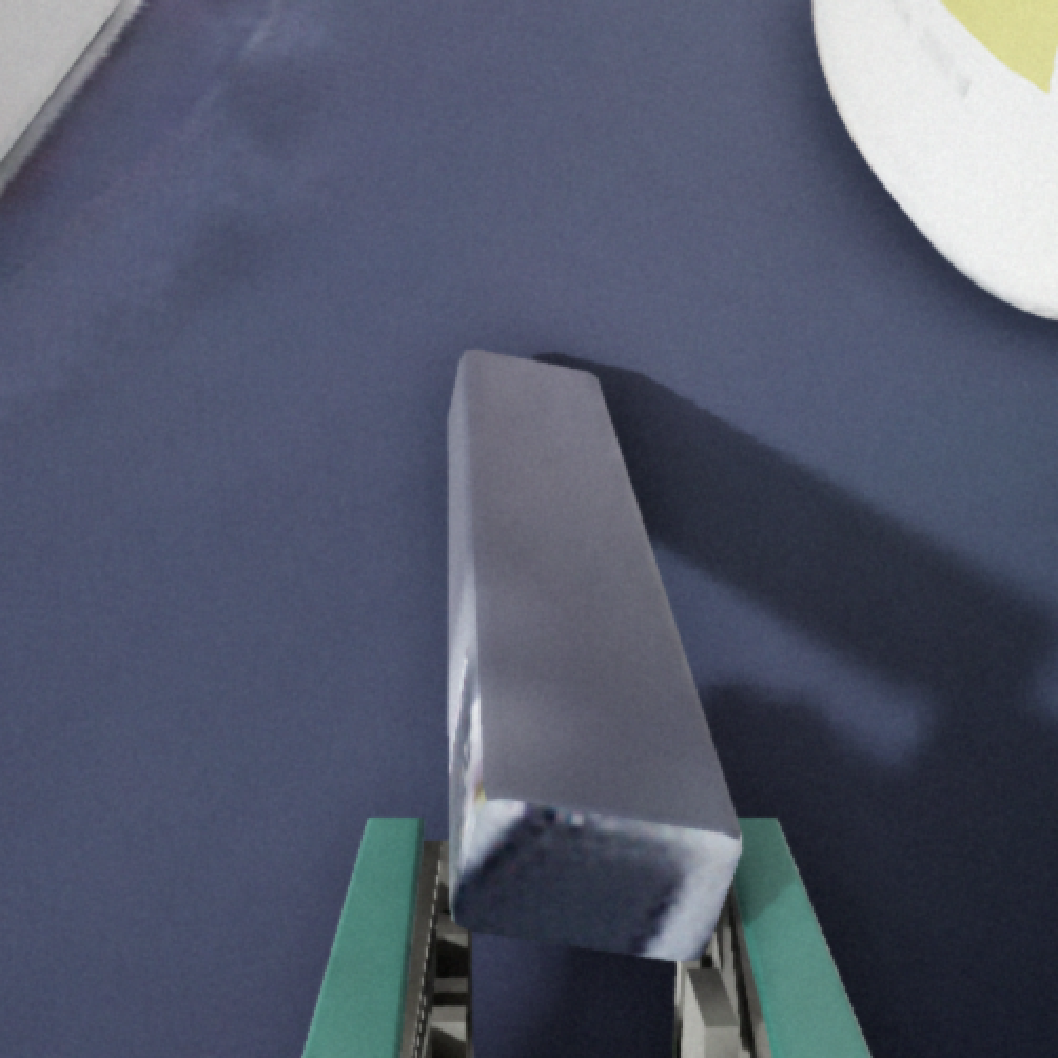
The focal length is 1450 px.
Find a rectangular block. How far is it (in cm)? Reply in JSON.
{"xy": [580, 726], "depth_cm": 9.0}
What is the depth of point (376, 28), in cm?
20.8
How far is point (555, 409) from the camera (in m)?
0.148
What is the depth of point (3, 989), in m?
0.135
